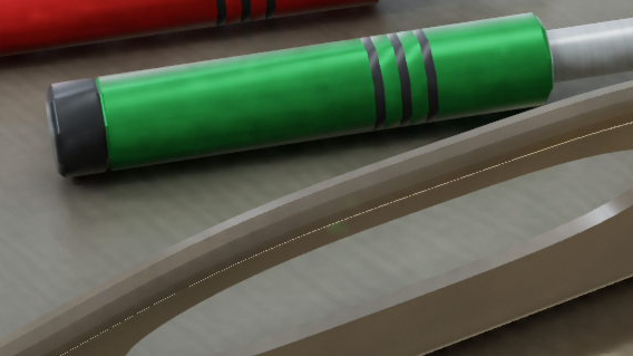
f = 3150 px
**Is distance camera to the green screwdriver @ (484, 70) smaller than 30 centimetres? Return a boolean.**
false

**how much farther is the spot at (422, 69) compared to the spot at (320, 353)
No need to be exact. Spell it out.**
seven centimetres

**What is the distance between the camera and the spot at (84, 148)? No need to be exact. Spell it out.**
forty-six centimetres

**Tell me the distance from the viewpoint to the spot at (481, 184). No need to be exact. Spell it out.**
thirty-eight centimetres

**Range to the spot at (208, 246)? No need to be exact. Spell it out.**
thirty-six centimetres

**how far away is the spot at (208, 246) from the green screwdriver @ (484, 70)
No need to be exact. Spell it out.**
twelve centimetres

